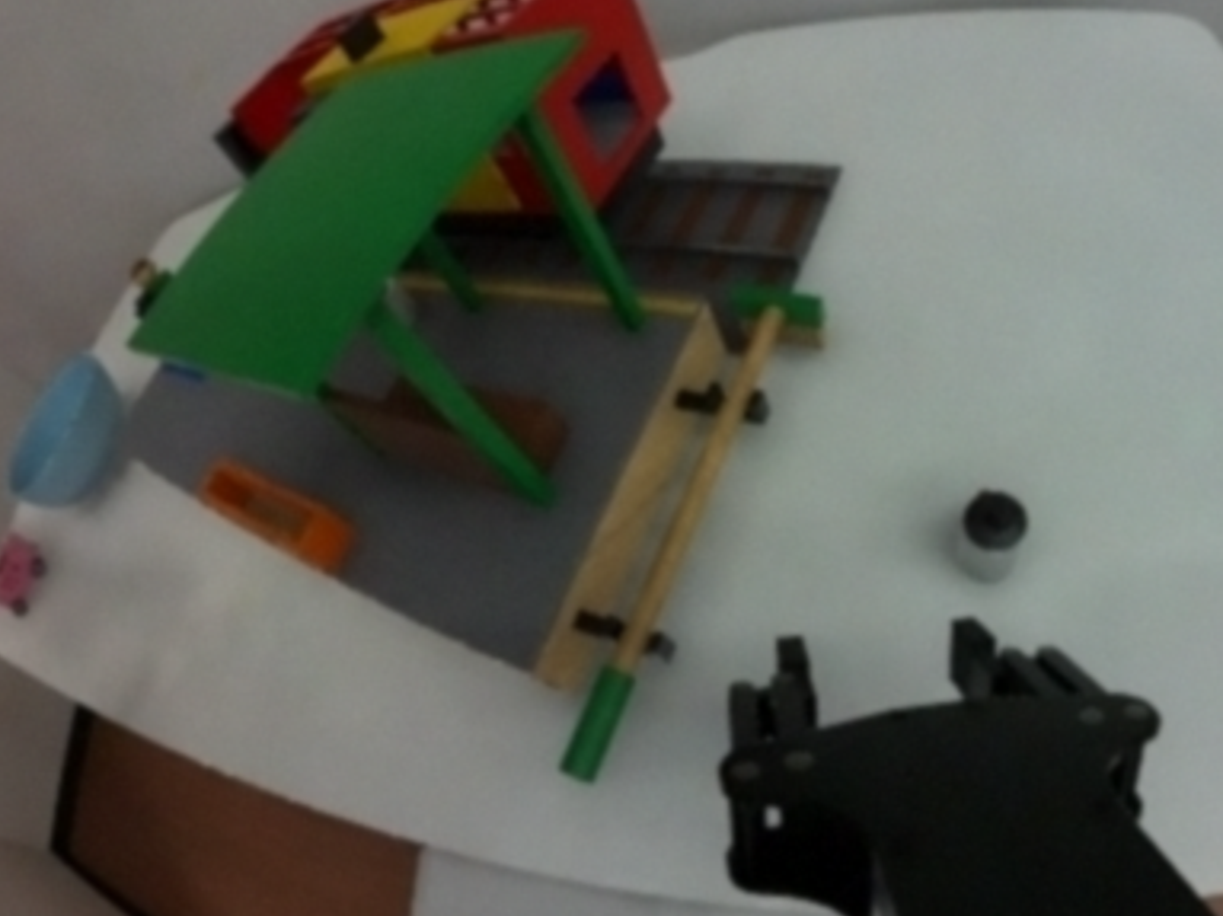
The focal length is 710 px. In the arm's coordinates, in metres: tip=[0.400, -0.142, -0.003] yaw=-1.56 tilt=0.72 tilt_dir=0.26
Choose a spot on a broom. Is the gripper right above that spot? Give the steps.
Broom: at (592, 735)
Where the gripper would land: (887, 705)
Offset right in the picture ≈ -0.100 m
Offset up in the picture ≈ -0.006 m
Picture right, in the arm's axes = (cos(yaw), sin(yaw)) = (cos(-1.56), sin(-1.56)) = (0.011, -1.000)
Picture up, in the arm's axes = (-sin(yaw), cos(yaw)) = (1.000, 0.011)
Move = offset right · picture right + offset up · picture up = -0.100 · (0.011, -1.000) + (-0.006) · (1.000, 0.011) = (-0.007, 0.100) m
Target = tip + move = (0.400, -0.142) + (-0.007, 0.100) = (0.393, -0.042) m
Length of the move = √((-0.007)² + 0.100²) = 0.100 m
Lined up (within 0.02 m)? 0.100 ≥ 0.02, so no
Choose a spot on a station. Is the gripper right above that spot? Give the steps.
Station: at (512, 205)
Where the gripper would land: (887, 705)
Offset right in the picture ≈ -0.146 m
Offset up in the picture ≈ 0.263 m
Picture right, in the arm's axes = (cos(yaw), sin(yaw)) = (cos(-1.56), sin(-1.56)) = (0.011, -1.000)
Picture up, in the arm's axes = (-sin(yaw), cos(yaw)) = (1.000, 0.011)
Move = offset right · picture right + offset up · picture up = -0.146 · (0.011, -1.000) + 0.263 · (1.000, 0.011) = (0.261, 0.149) m
Target = tip + move = (0.400, -0.142) + (0.261, 0.149) = (0.661, 0.007) m
Length of the move = √(0.261² + 0.149²) = 0.301 m
Lined up (within 0.02 m)? 0.301 ≥ 0.02, so no
